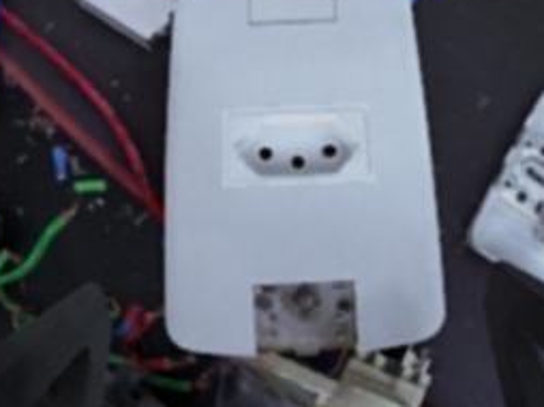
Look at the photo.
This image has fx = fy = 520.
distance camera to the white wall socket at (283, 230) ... 13.9cm
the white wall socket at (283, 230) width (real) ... 7.6cm
